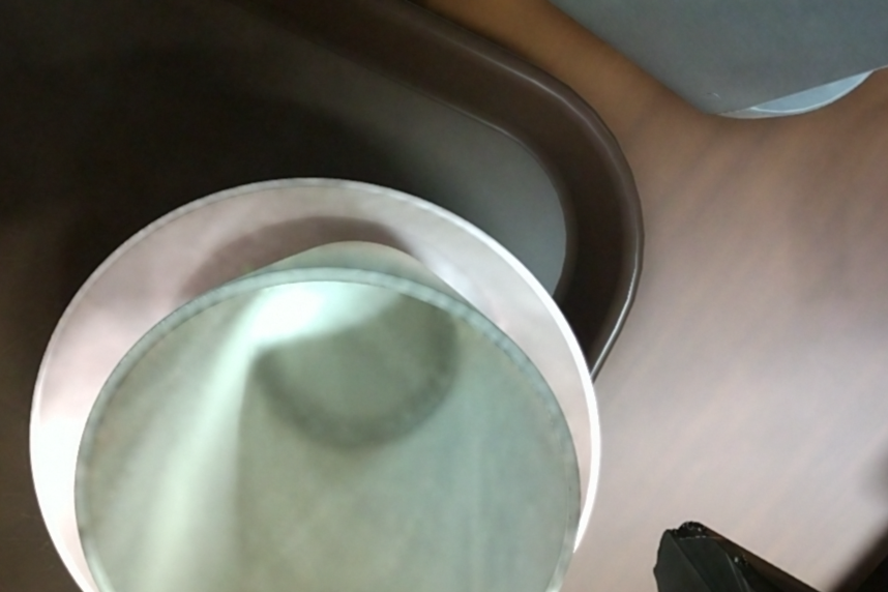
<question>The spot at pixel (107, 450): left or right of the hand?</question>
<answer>left</answer>
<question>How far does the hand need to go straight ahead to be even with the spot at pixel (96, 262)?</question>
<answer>3.9 in</answer>
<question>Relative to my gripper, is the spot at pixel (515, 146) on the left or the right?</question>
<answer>right</answer>
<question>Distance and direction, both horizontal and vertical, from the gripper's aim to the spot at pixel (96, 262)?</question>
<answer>2.8 in left, then 0.2 in up</answer>
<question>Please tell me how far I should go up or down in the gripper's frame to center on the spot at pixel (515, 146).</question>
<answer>1.3 in up</answer>
